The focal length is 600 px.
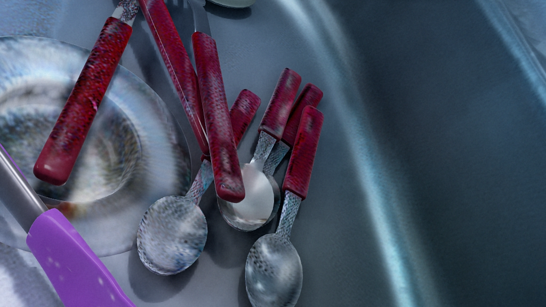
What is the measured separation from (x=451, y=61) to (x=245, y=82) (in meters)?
0.111

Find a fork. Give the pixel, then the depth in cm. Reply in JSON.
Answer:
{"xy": [204, 43], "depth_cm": 28.8}

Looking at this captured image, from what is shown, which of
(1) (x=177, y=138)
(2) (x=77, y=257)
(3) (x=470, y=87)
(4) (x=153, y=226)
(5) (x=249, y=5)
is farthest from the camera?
(5) (x=249, y=5)

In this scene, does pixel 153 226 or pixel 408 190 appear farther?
pixel 408 190

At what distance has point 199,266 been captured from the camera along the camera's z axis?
24.1 centimetres

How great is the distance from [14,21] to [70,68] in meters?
0.033

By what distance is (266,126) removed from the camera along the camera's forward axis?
0.291 metres

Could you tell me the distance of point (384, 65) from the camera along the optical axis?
1.168ft

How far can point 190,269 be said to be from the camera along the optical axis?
0.237 metres

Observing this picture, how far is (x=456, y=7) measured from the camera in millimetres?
324

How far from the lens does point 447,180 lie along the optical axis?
0.295m

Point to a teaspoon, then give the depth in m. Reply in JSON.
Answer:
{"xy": [248, 216], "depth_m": 0.253}

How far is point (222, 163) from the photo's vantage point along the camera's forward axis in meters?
0.244

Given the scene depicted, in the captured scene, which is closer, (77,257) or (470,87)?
(77,257)

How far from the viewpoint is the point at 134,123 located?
0.271 m

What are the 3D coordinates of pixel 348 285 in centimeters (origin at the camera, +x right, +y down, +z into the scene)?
(3.5, 6.0, 27.3)

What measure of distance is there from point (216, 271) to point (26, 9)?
152mm

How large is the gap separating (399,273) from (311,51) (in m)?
0.158

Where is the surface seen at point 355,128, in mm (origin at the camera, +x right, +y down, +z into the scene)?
(48, -14, 346)
